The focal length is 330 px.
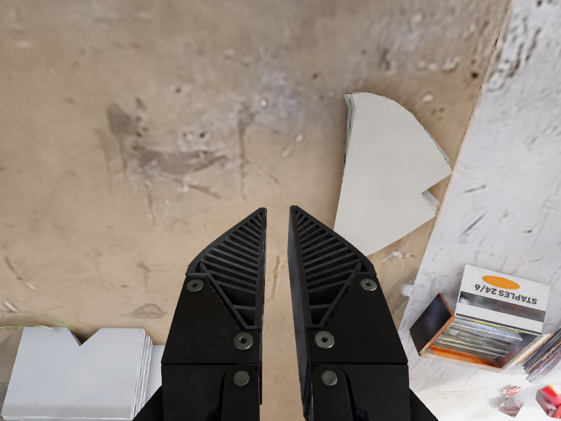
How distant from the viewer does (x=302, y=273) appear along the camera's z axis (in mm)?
104

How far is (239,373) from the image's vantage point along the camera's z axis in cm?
7.5

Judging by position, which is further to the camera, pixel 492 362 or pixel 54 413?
pixel 492 362

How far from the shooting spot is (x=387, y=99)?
15.8 cm

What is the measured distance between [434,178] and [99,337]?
10.36 inches

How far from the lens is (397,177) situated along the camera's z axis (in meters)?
0.18

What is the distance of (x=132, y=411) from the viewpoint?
0.24 metres

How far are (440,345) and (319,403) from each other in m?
0.22

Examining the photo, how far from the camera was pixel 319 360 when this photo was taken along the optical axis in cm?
7.9

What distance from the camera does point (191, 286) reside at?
98mm

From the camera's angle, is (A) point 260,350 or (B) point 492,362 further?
(B) point 492,362

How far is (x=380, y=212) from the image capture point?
0.629 feet

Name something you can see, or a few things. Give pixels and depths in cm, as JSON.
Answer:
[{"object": "pale grey card", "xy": [402, 157], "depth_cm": 17.4}]

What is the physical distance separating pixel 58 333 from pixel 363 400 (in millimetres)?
269

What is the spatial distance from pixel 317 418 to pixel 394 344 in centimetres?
2.8

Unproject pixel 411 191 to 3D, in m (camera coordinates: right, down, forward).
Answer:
(0.072, -0.011, 0.184)

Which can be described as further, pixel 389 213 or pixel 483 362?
pixel 483 362

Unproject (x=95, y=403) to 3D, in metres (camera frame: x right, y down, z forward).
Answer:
(-0.135, 0.142, 0.236)
